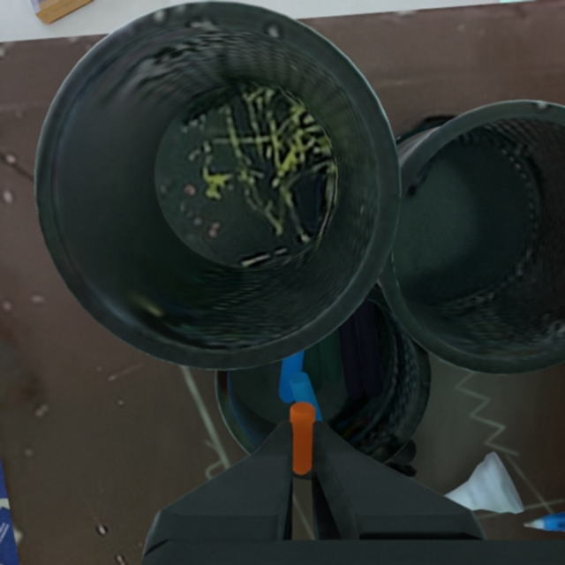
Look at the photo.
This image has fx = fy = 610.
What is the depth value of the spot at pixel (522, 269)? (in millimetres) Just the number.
199
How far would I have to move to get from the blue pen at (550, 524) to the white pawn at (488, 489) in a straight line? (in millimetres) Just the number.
25
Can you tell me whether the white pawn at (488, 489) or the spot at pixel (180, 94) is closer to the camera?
spot at pixel (180, 94)
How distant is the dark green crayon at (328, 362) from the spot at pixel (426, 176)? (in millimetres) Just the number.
70
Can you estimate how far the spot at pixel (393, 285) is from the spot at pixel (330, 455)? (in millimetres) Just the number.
41
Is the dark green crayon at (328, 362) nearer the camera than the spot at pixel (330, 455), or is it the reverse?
spot at pixel (330, 455)
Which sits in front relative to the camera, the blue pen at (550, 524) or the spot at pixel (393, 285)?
spot at pixel (393, 285)
